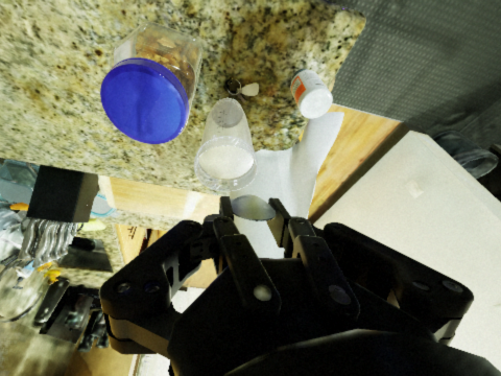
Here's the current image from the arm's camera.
Operator: Seen from my wrist camera, is the white bottle at (313, 100) above or below my line, and how far? Reply in plain English.
Robot: 9.1 centimetres up in the wrist view.
Operator: on the wrist cam picture how far up or down is the tall clear plastic container at (222, 131) from where the fingers aim
Reply in plain English.
Robot: That's 4.5 centimetres up, gripper frame.
Operator: I need the approach-axis distance from the fingertips to the container at (141, 42). Reply in plain English.
Robot: I'd say 17.4 centimetres.
